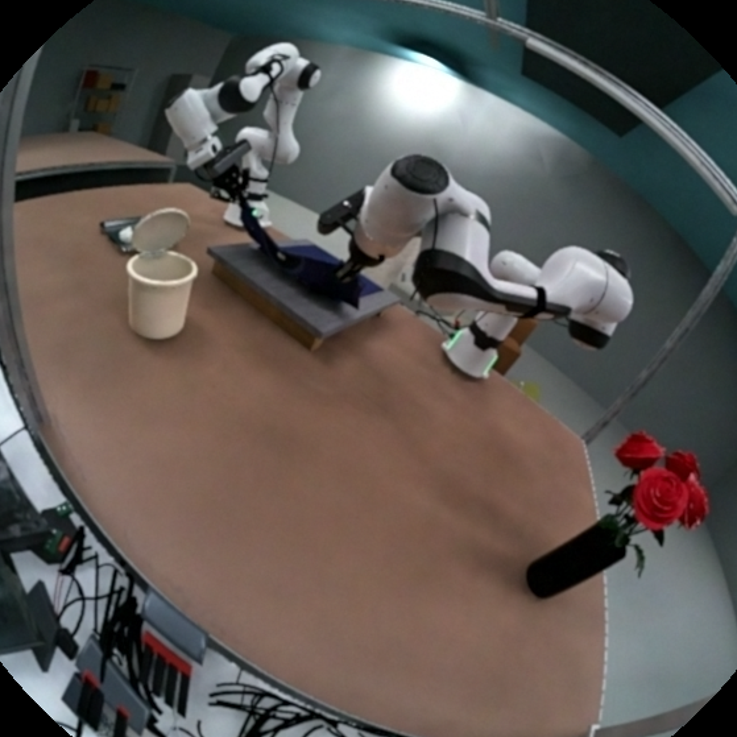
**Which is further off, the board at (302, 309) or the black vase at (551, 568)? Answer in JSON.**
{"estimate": "board"}

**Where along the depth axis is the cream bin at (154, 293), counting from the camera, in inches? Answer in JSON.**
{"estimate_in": 18.7}

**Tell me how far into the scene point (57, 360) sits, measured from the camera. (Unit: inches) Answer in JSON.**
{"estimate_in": 15.1}

